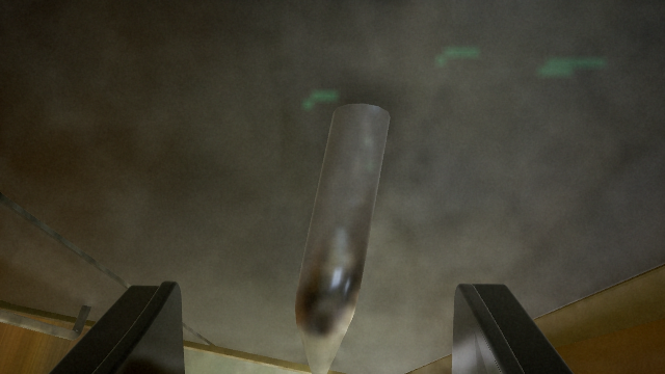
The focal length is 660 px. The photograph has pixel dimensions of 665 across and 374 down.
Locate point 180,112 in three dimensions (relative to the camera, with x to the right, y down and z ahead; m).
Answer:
(-0.028, -0.014, 0.121)

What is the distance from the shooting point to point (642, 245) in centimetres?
13.9

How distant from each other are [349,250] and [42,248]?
26.3cm

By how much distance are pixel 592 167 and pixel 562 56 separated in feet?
0.111

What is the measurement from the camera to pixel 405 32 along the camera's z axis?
3.25 inches

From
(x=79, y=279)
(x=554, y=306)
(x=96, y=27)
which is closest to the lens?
(x=96, y=27)

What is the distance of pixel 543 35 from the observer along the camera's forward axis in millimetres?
78

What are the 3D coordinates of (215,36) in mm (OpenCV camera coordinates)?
(-16, -21, 93)

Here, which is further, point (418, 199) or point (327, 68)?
point (418, 199)

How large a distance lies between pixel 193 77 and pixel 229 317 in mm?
333

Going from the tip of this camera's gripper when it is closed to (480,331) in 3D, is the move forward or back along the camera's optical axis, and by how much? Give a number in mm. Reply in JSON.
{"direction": "back", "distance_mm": 20}

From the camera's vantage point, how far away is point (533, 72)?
8.5 centimetres

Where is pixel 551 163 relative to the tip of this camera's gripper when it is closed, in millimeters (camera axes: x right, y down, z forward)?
(38, -27, 15)

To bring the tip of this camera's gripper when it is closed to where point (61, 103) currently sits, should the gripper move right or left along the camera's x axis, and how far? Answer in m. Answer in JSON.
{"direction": "left", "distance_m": 0.050}

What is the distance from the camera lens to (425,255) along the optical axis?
0.181 m

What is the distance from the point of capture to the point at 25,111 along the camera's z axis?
5.41 inches

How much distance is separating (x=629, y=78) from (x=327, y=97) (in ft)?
0.141

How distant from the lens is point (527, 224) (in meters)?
0.141

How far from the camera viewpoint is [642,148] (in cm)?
9.9

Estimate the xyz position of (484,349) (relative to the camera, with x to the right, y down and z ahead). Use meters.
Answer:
(0.017, 0.018, 0.073)

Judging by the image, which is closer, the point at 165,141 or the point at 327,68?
the point at 327,68

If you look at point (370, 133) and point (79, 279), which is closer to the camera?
point (370, 133)

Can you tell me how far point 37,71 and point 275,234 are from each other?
0.091 metres

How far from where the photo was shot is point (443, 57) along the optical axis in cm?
8.6

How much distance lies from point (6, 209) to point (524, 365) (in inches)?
8.64

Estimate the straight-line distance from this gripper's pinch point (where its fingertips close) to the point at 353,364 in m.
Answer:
0.489

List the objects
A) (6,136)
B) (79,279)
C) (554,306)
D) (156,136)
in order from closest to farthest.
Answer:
(156,136) < (6,136) < (554,306) < (79,279)
